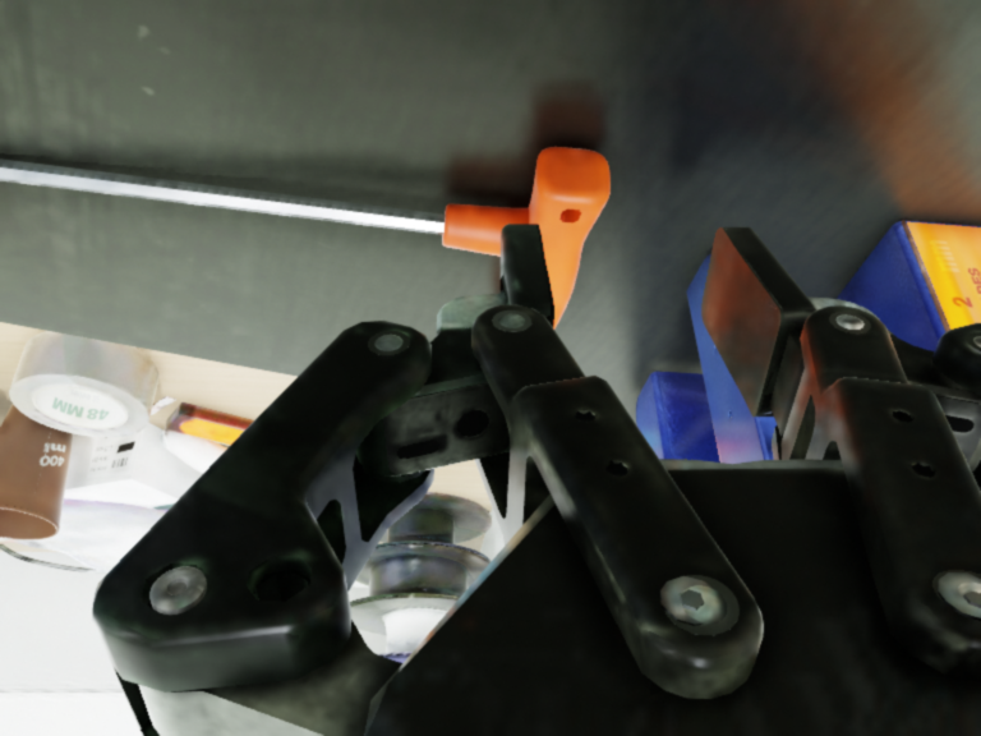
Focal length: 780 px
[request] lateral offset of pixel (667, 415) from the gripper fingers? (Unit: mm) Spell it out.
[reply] Thirty-six millimetres to the right
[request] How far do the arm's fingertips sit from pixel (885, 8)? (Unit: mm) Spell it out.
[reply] Seventy-seven millimetres
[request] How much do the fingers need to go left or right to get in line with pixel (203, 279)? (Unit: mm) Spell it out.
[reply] One hundred twelve millimetres to the left
